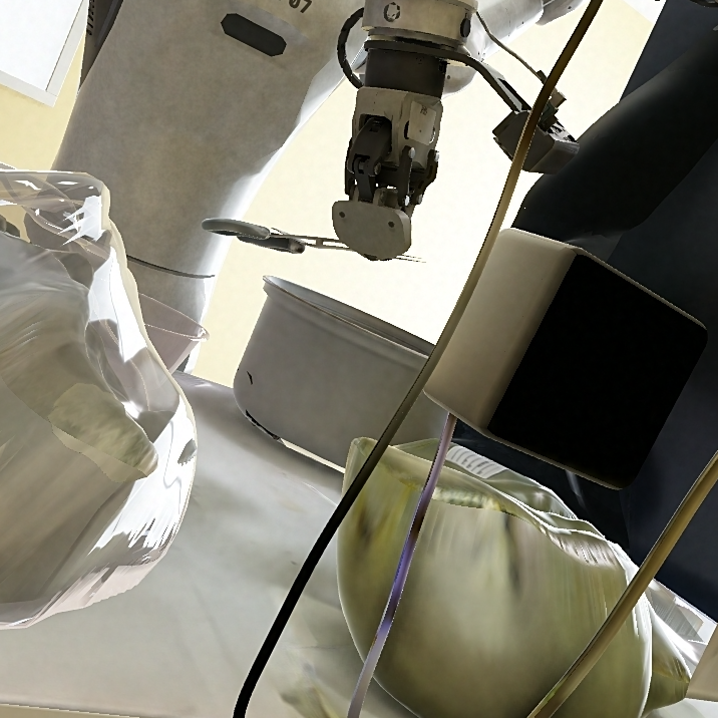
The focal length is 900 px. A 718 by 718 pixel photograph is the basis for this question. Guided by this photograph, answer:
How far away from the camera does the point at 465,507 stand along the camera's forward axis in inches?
18.69

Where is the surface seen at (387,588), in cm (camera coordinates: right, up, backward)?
(1.4, -11.0, -43.6)

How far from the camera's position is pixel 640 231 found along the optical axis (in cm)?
117.3

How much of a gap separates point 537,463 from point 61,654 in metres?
0.75

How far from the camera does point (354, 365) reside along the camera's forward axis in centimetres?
78.8

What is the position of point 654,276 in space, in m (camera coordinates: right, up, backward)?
(0.370, 0.104, -1.130)

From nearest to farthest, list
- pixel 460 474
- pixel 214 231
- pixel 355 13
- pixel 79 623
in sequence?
pixel 79 623 < pixel 460 474 < pixel 355 13 < pixel 214 231

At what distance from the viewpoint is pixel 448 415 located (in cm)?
42.1

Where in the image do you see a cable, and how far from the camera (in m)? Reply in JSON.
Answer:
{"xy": [512, 174], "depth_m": 0.311}

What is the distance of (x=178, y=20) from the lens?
2.869 feet

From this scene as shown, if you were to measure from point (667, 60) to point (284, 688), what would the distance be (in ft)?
3.59

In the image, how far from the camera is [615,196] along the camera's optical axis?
1122 mm

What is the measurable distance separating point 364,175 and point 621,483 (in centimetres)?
33.1

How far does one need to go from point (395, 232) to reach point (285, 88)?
1.251 ft

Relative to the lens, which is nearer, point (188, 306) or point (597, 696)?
point (597, 696)

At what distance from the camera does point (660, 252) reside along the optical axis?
1134 millimetres

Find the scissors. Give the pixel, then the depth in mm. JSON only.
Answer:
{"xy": [235, 227], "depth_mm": 702}

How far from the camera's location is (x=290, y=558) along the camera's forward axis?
22.18 inches

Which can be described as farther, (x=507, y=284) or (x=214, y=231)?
(x=214, y=231)
